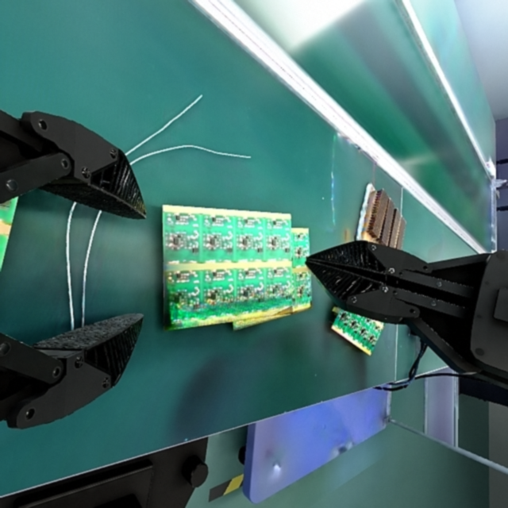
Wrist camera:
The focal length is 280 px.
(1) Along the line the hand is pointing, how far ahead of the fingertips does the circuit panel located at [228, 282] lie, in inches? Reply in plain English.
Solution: Only counting the approach direction, the circuit panel located at [228, 282] is forward of the fingertip plane by 2.0 inches.
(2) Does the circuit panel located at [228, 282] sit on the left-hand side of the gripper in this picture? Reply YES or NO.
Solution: NO
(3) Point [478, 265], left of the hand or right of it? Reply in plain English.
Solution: With respect to the fingers, point [478, 265] is located on the right.
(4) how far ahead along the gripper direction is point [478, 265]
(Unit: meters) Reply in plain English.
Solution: Ignoring sideways offset, point [478, 265] is ahead of the fingertips along the tool axis by 0.036 meters.
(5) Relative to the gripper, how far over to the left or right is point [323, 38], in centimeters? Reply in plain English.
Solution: Relative to the jaws, the side-to-side position of point [323, 38] is 15.9 centimeters right.
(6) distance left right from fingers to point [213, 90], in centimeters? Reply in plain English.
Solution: Measured sideways from the fingers, the position of point [213, 90] is 3.3 centimeters right.
